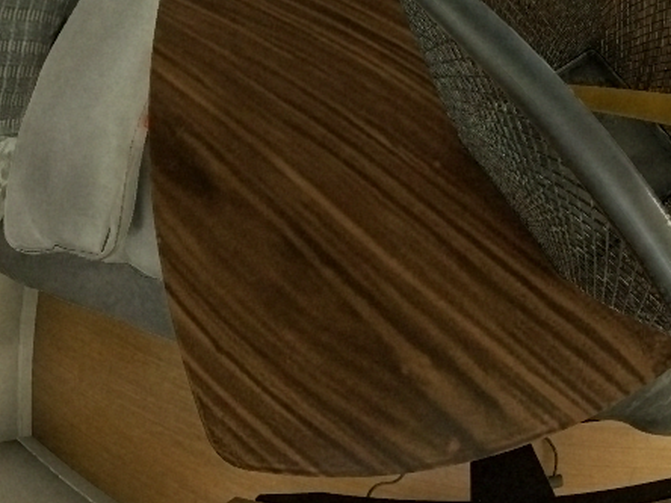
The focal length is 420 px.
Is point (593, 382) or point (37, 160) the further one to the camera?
point (37, 160)

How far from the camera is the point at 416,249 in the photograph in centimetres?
14.6

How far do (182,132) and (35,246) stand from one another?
57.8 cm

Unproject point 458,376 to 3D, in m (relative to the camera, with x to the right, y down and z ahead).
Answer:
(0.042, 0.044, 0.138)

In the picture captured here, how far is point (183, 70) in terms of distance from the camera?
0.19 meters

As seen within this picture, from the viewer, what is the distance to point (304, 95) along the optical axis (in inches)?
6.50

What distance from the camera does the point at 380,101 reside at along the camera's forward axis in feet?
0.51

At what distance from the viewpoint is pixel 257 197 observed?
0.17 meters

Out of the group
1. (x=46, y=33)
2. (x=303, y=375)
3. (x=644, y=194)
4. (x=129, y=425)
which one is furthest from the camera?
(x=129, y=425)

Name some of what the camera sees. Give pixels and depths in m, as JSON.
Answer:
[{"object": "grey mesh penholder", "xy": [590, 191], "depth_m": 0.034}]

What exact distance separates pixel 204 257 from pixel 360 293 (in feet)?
0.22

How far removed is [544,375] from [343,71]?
14.0 centimetres

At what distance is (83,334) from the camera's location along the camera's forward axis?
1466 millimetres

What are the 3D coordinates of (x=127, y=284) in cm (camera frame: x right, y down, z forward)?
(-45.2, 7.8, 84.1)

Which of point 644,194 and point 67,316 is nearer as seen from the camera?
point 644,194

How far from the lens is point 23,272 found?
1.02m

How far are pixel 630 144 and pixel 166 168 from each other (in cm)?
19.5

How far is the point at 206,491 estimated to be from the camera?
1226 mm
